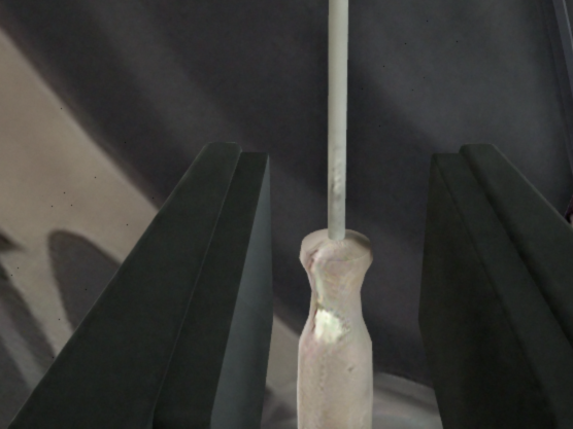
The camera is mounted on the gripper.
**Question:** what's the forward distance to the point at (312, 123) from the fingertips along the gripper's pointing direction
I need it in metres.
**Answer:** Estimated 0.042 m.

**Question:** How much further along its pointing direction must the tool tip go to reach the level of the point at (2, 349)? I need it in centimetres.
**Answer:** The point at (2, 349) is 3.7 cm ahead.

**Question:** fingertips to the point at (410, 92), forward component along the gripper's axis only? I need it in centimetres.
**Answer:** Estimated 4.4 cm.

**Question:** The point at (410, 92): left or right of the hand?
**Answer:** The answer is right.

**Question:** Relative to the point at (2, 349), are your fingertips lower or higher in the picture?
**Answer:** The fingertips are higher in the picture.

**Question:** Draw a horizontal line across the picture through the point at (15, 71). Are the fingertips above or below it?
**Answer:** The fingertips appear below the point at (15, 71) in the picture.

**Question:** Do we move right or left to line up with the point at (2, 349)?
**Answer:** The point at (2, 349)? left.

